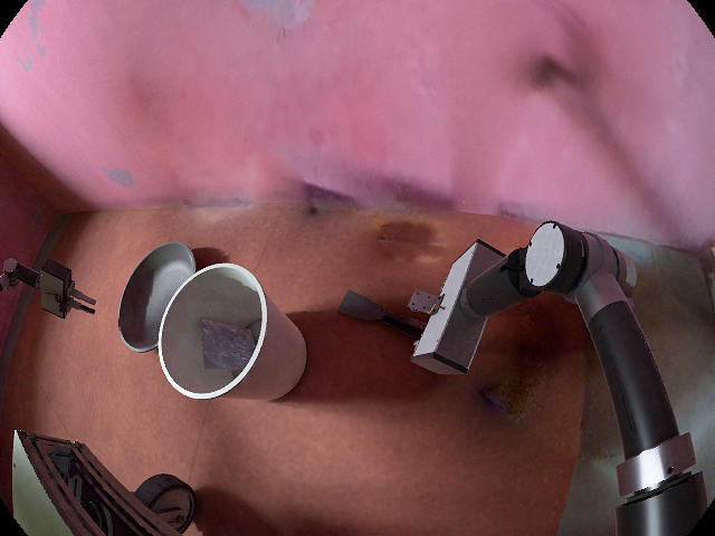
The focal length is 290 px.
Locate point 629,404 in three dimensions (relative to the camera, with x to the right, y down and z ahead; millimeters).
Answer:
(143, 72, 94)

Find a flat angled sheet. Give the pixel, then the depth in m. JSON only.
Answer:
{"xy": [234, 355], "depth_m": 0.494}

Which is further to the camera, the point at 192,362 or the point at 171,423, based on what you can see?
the point at 171,423

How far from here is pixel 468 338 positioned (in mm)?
287

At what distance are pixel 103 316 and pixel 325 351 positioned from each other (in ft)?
2.707

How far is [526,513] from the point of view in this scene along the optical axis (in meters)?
0.304

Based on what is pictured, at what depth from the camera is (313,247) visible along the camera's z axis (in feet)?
2.130

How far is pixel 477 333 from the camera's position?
0.290m

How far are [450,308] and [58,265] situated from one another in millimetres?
861

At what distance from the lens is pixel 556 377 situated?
40.5 centimetres

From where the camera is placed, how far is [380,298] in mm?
556

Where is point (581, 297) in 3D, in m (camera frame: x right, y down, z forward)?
(0.155, 0.020, 0.161)

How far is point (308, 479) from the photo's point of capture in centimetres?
41.4

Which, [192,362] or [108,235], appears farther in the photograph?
[108,235]

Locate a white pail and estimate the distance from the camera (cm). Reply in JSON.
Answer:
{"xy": [213, 284], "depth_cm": 46.4}

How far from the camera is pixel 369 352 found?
1.672ft

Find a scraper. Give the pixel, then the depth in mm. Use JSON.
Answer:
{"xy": [349, 305], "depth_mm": 559}

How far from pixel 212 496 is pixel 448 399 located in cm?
50.7

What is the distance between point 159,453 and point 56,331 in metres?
0.918

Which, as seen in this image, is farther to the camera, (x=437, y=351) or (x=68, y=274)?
(x=68, y=274)
